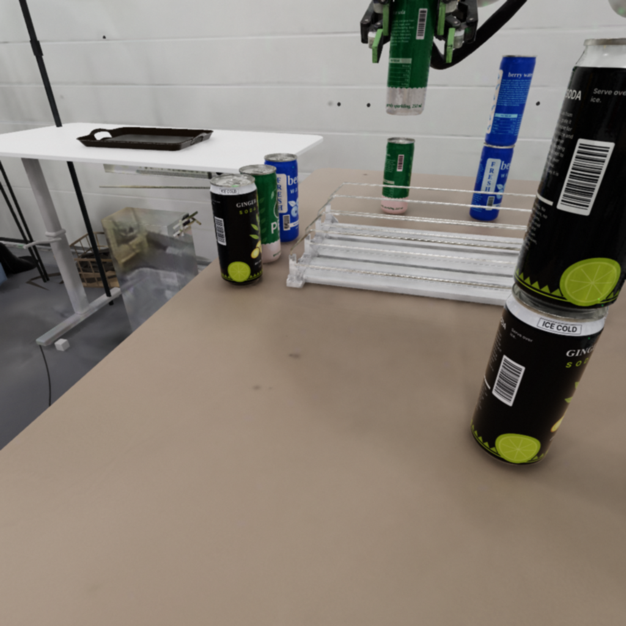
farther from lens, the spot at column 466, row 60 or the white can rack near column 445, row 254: spot at column 466, row 60
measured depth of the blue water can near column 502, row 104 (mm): 667
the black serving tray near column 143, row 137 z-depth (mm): 1541
